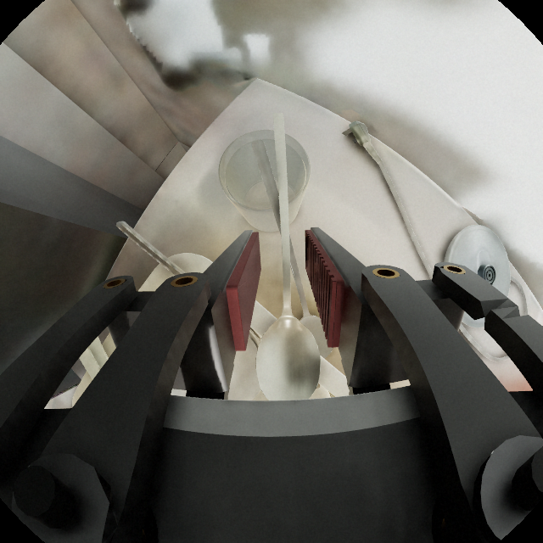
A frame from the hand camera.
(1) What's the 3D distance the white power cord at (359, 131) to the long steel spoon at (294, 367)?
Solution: 29.6 cm.
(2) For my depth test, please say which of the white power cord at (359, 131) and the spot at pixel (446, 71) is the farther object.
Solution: The white power cord at (359, 131).
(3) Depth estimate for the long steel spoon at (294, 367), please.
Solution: 18.4 cm.
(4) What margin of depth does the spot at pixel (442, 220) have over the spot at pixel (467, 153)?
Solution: 8.6 cm.
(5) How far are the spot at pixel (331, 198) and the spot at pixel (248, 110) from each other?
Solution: 18.2 cm.
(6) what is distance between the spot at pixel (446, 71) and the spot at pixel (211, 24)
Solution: 32.0 cm.
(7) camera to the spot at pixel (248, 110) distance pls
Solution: 30.6 cm.
